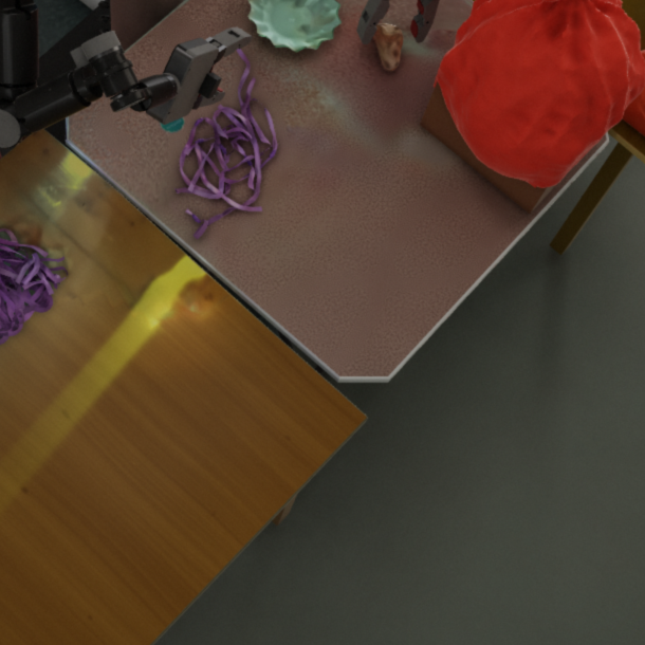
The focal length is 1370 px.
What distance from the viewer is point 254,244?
264.4cm

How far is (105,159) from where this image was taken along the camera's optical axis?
2.67 m

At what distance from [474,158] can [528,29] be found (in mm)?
360

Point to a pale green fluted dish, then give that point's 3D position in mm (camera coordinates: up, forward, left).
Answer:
(290,15), at (639, 2831, 67)

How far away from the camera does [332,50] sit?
282.2cm

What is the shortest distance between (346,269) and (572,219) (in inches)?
37.79

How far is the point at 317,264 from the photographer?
8.678ft

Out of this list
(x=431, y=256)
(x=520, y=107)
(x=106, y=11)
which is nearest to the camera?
(x=520, y=107)

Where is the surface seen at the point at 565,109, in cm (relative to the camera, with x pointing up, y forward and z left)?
(38.6, 245.4, -43.9)

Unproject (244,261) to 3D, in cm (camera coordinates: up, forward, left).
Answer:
(11.7, 262.9, 14.9)

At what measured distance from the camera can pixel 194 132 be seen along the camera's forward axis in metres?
2.71

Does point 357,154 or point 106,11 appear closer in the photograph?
point 357,154

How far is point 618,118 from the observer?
2.54 m

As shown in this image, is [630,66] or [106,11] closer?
[630,66]

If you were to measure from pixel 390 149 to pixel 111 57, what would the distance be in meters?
0.72

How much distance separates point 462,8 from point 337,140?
43.1cm

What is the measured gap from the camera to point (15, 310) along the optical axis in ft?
8.30

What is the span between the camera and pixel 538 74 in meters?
2.43
